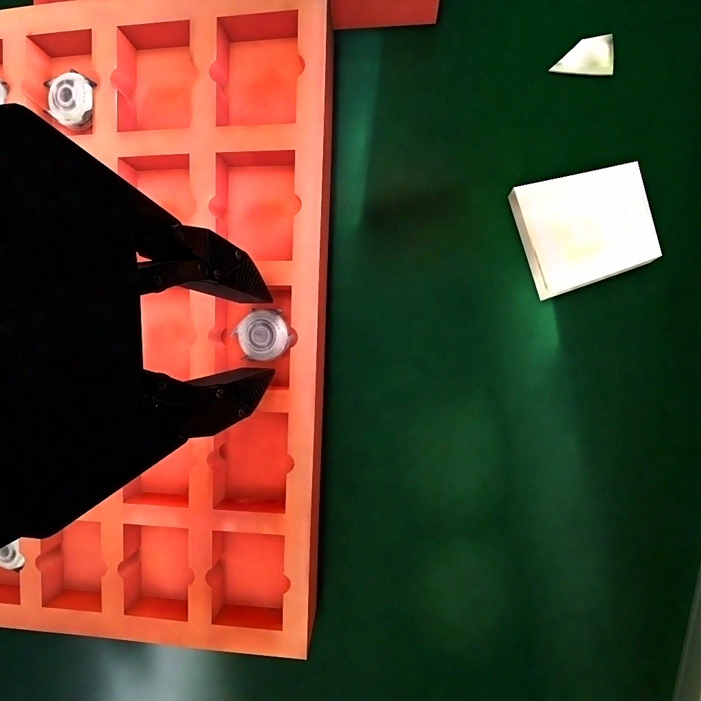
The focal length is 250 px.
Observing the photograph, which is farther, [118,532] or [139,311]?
[118,532]

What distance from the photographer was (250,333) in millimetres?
198

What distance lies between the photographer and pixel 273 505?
0.672 feet

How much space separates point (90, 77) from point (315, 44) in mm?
199

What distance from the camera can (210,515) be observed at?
20.1 centimetres

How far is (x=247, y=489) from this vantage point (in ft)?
0.704

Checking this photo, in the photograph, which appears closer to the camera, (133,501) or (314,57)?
(314,57)

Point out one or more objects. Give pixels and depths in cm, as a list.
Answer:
- white rectangular block (568,222): 19.0 cm

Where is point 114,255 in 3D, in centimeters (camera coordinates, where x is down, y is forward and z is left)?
(-2.4, 6.4, 6.0)

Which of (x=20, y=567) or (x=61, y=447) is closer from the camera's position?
(x=61, y=447)

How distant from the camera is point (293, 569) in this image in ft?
0.643

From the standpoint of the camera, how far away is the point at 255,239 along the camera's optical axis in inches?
8.03

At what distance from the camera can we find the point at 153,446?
9.6 cm

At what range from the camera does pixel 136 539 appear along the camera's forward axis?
22.3 cm

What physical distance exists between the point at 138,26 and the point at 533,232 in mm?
341

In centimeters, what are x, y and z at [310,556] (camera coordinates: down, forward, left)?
(16.4, 19.8, 3.2)

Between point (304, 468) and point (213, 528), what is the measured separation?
0.093 m

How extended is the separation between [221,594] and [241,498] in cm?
8.8
